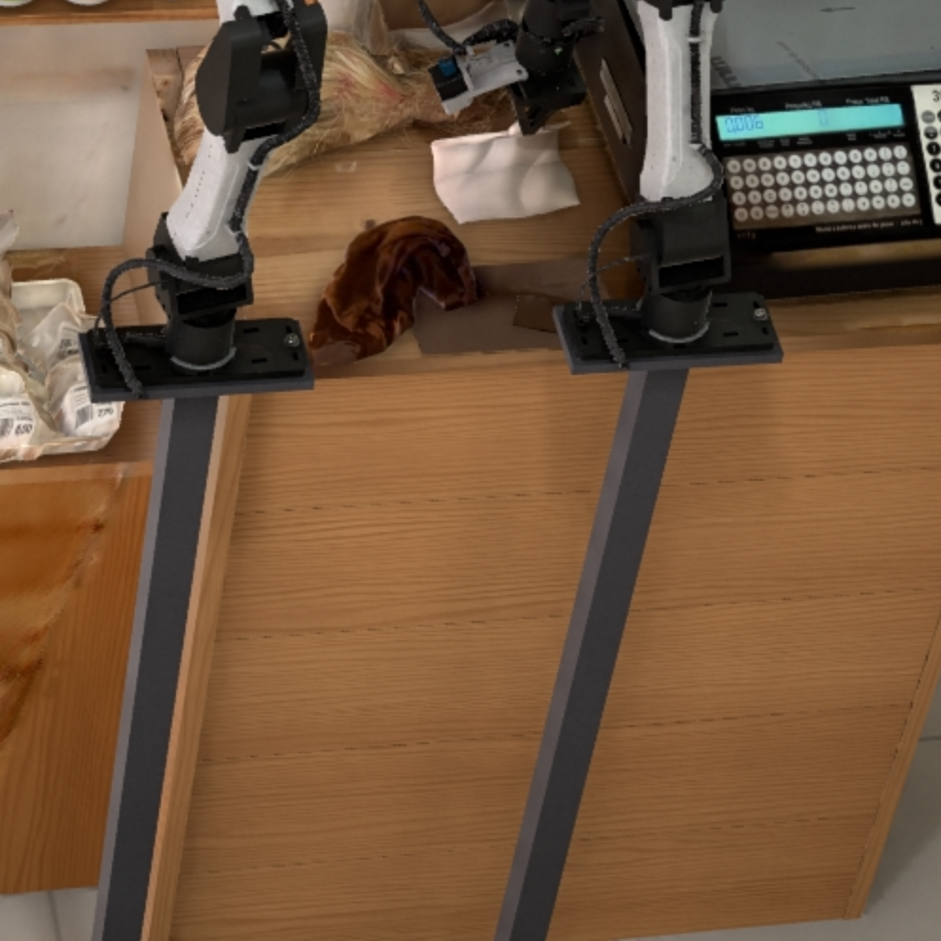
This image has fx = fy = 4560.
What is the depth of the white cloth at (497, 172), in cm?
487.1
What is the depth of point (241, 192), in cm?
402.7
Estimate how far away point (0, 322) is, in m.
4.714
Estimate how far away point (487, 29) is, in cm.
448.3
